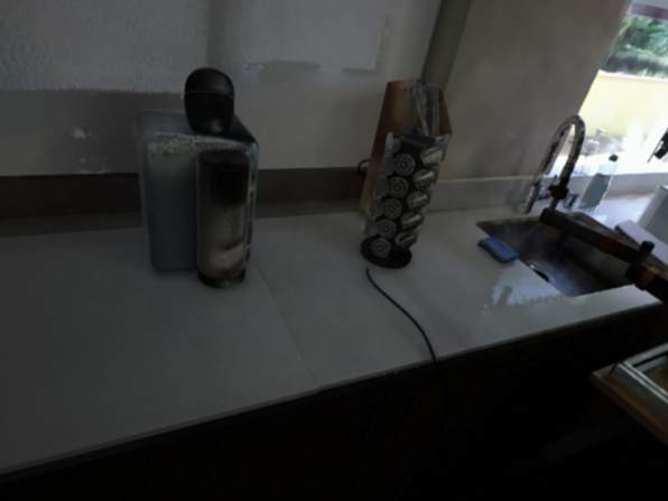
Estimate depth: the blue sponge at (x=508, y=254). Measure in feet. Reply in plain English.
The range from the camera to the blue sponge at (x=508, y=254) is 4.4 ft.

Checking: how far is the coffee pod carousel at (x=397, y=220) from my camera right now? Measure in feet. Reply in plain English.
From where the picture was taken, the coffee pod carousel at (x=397, y=220) is about 3.8 ft away.

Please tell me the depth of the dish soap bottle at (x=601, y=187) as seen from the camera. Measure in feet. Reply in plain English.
The image puts the dish soap bottle at (x=601, y=187) at a depth of 5.7 ft.

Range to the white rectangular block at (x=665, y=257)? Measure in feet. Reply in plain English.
The white rectangular block at (x=665, y=257) has a depth from the camera of 5.0 ft.

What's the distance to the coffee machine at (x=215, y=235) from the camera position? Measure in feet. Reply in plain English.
In camera coordinates, the coffee machine at (x=215, y=235) has a depth of 3.1 ft.

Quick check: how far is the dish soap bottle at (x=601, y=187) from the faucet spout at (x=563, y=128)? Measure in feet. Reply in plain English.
Measured point to point, the dish soap bottle at (x=601, y=187) and the faucet spout at (x=563, y=128) are 1.3 ft apart.

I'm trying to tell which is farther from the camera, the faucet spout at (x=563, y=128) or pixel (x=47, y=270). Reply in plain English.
Ranking the faucet spout at (x=563, y=128) and pixel (x=47, y=270) by depth, the farther comes out as the faucet spout at (x=563, y=128).

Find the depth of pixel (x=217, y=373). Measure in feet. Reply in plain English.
Pixel (x=217, y=373) sits 2.7 ft from the camera.

